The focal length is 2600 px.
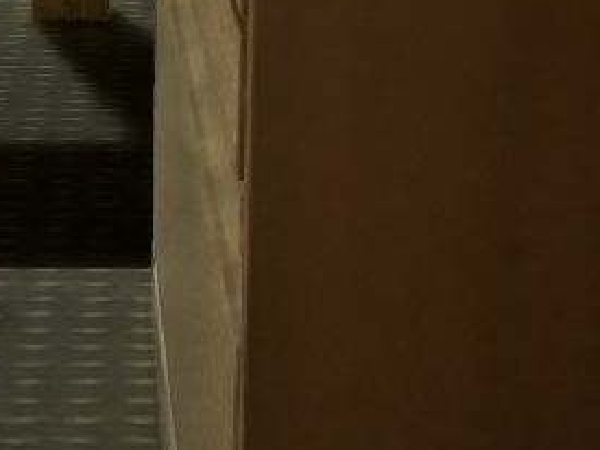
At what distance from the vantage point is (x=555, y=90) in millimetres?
691

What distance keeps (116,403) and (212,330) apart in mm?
395

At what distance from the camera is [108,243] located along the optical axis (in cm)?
146.9

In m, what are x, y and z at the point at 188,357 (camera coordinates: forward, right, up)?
(0.985, -0.042, -0.049)

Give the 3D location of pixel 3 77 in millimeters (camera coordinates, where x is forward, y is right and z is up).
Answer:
(1847, -209, 104)

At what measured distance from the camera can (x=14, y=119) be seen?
1.74 m

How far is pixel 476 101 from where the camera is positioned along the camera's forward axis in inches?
27.15

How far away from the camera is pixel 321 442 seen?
0.71 meters

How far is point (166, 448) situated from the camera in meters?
1.14

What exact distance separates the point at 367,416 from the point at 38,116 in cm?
105.4

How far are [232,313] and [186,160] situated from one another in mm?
263

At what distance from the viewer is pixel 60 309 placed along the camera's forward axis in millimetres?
1357

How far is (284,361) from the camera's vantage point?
706 millimetres

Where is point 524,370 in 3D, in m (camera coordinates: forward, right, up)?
(0.713, 0.061, -0.040)

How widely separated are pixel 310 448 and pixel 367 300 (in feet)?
0.15

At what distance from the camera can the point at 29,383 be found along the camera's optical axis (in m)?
1.25

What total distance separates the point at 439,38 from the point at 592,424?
0.12 m
